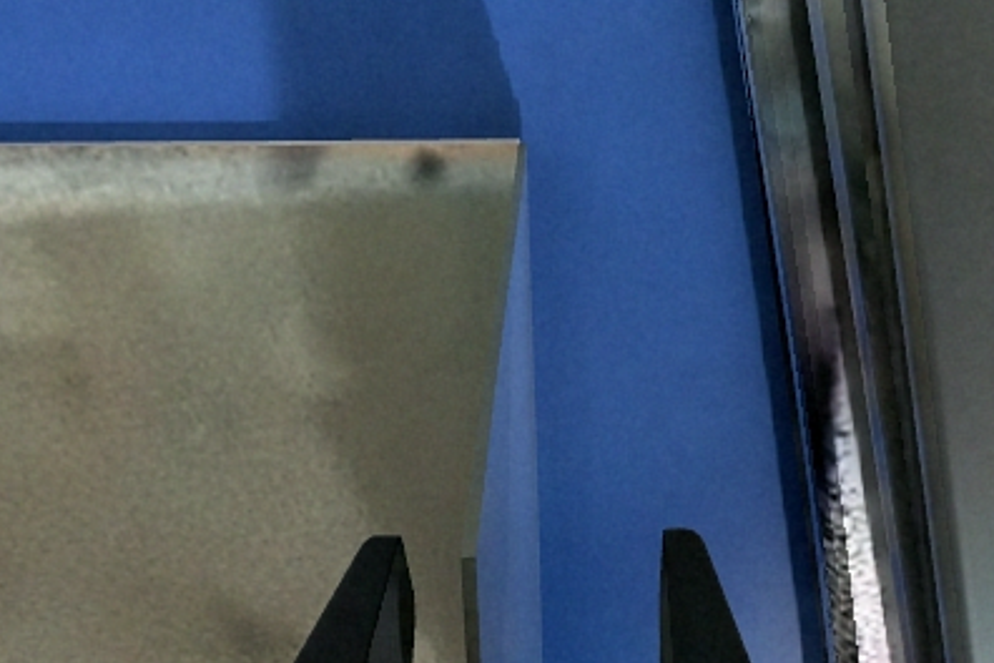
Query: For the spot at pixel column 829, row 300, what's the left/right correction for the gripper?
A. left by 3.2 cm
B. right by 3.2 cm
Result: B. right by 3.2 cm
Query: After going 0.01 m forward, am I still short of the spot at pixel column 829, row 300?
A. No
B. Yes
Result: B. Yes
